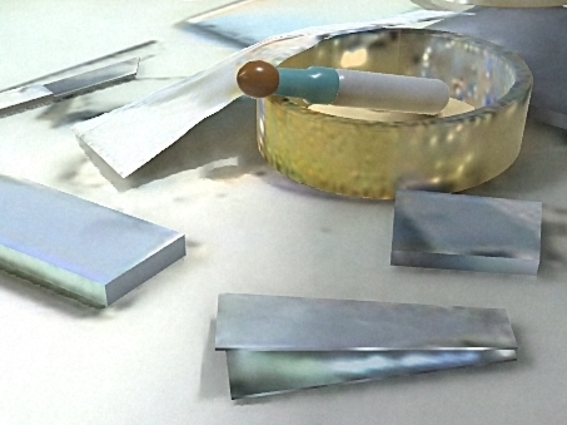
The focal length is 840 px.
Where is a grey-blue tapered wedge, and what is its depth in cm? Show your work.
Position in the image: (351, 335)
Opposite edges: (215, 345), (506, 362)
Size in pixels = √((506 − 215)² + (362 − 345)²) = 291 px
Physical size ≈ 6.7 cm
Depth = focal length × physical size / size in pixels = 840 × 6.7 / 291 = 19.3 cm
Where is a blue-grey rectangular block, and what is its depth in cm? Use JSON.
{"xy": [124, 255], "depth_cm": 22.8}
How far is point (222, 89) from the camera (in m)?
0.276
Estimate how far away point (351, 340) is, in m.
0.188
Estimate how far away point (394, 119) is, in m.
0.286
